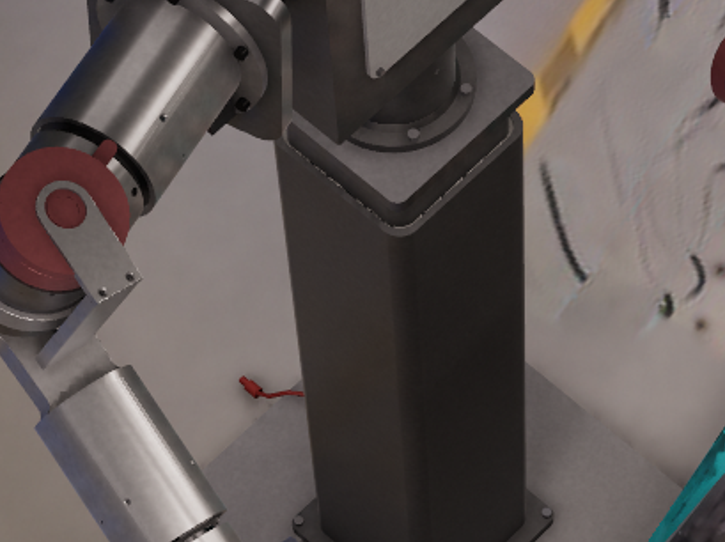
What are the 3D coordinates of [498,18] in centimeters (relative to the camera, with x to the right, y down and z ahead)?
(15.3, -28.3, 401.9)

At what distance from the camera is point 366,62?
8.868ft

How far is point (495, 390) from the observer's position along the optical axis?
10.979 ft

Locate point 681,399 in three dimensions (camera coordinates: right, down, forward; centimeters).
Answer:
(33.5, 13.5, 376.7)

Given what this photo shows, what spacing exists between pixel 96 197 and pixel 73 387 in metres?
0.161

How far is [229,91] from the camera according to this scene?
2577mm

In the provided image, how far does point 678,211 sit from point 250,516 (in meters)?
0.590

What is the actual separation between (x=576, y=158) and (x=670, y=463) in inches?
15.18

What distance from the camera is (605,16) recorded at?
4014mm

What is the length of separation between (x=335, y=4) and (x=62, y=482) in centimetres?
125.0

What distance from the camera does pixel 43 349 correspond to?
2.506m

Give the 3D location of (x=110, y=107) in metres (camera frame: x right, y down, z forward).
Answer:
(-0.175, -0.114, 2.505)

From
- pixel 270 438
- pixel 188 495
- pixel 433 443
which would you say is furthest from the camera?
pixel 270 438

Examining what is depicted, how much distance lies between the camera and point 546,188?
153.71 inches

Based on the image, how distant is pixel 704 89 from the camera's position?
3.960 meters

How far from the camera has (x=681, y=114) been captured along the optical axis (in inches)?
155.32

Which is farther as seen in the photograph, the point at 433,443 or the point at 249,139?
the point at 249,139

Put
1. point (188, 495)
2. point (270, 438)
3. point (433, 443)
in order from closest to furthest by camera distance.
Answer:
point (188, 495) → point (433, 443) → point (270, 438)

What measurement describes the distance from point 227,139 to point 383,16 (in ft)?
4.252

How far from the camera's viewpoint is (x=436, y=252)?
9.951 feet

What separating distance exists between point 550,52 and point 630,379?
42.3 centimetres

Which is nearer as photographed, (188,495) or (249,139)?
(188,495)
